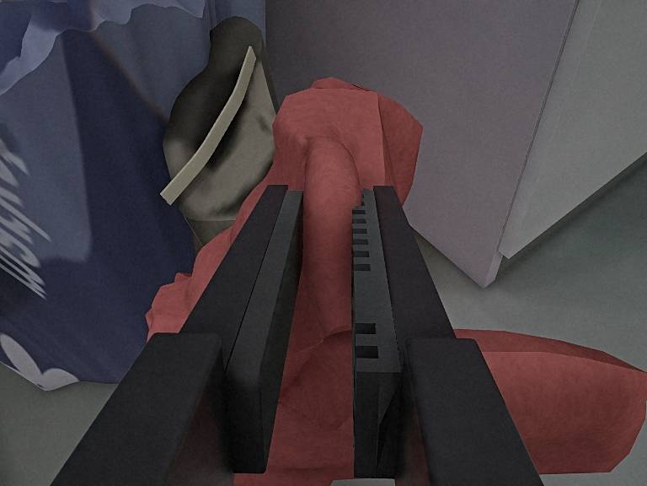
Between pixel (134, 269) and pixel (498, 253), how much farther out is the latter? Tell me briefly.
Answer: Around 0.138 m deeper.
Which object has the greater depth, pixel (127, 108) or pixel (485, 473)? Answer in a sentence.
Answer: Pixel (127, 108) is further away.
How far does pixel (224, 421) lie from the point of view of this shot? Answer in a sentence.
Answer: I'd say 0.047 m.
Kindly provide the distance between pixel (498, 253) and pixel (356, 348). Answer in a sentence.
Answer: I get 0.519 m.
Need the closer of pixel (644, 392) and pixel (356, 348) to the camera. Tell me briefly.
Answer: Pixel (356, 348), I think.
I need the actual distance from pixel (127, 108) to pixel (224, 421), not the on-screen one. Tell me briefly.
Answer: approx 0.315 m
